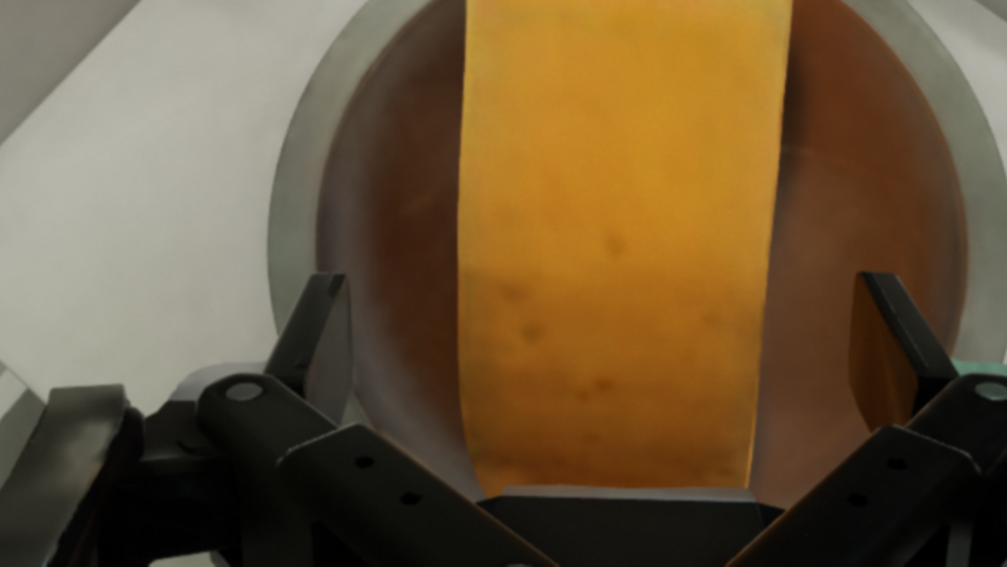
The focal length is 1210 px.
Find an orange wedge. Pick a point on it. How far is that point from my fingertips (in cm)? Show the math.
Where the fingertips would meet: pixel (596, 293), depth ≈ 21.9 cm
Orange wedge: pixel (607, 296), depth ≈ 20.9 cm
Ahead = object depth - fingertip depth = 20.9 - 21.9 = -1.0 cm
Right of the fingertips ≈ 0.2 cm
Down from the fingertips ≈ -0.1 cm
Total distance = √(ahead² + right² + down²) = √((-1.0)² + 0.2² + (-0.1)²) = 1.0 cm
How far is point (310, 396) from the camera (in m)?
0.172
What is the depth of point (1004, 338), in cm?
25.9
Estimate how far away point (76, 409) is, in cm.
15.4
